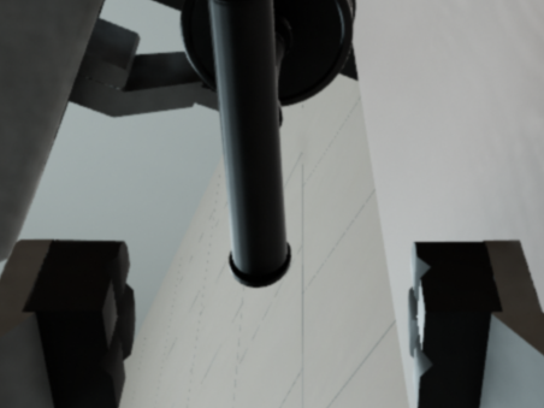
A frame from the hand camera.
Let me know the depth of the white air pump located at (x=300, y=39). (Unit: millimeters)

213

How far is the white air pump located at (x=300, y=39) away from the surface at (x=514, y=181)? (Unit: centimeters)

27.1

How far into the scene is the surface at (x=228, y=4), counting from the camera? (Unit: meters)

0.159

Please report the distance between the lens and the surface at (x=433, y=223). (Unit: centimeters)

54.1

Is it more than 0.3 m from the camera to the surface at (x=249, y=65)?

No.

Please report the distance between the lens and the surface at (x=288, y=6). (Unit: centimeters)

20.9

